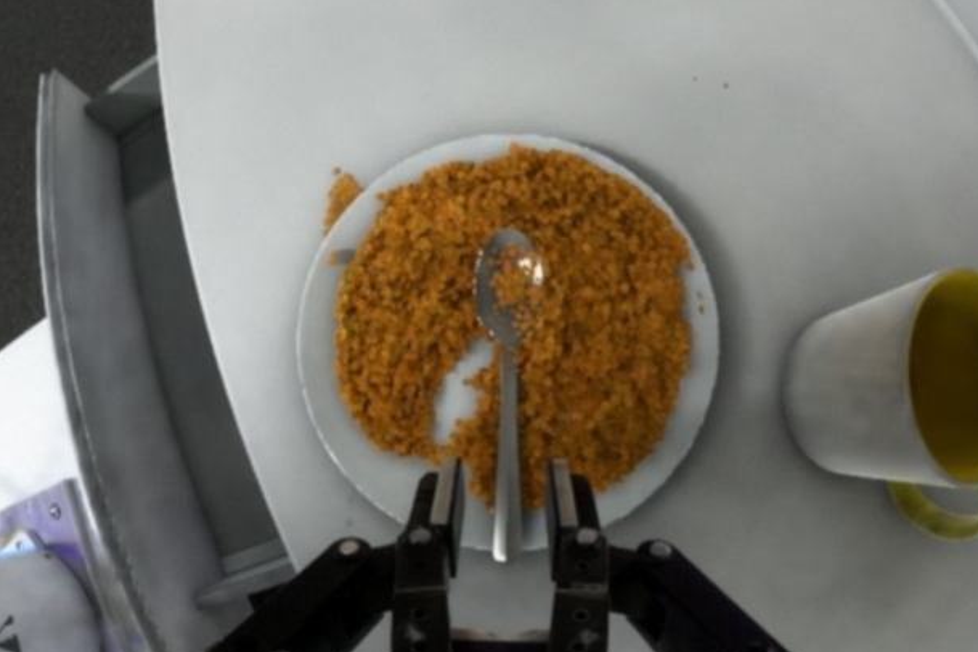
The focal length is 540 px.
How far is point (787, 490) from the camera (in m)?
0.23
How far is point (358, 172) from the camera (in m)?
0.26
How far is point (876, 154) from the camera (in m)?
0.26
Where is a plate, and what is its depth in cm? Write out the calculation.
Pixel: (434, 371)
Endpoints: (308, 409), (706, 273)
Size in pixels = √((706 − 308)² + (409 − 273)²) = 421 px
Real size ≈ 18.9 cm
Distance from the camera = focal length × real size ÷ size in pixels = 540 × 18.9 ÷ 421 = 24.2 cm
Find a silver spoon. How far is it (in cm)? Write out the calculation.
Pixel: (509, 537)
Endpoints: (509, 228), (509, 564)
Size in pixels = 564 − 228 = 336 px
Real size ≈ 14.6 cm
Distance from the camera = focal length × real size ÷ size in pixels = 540 × 14.6 ÷ 336 = 23.5 cm
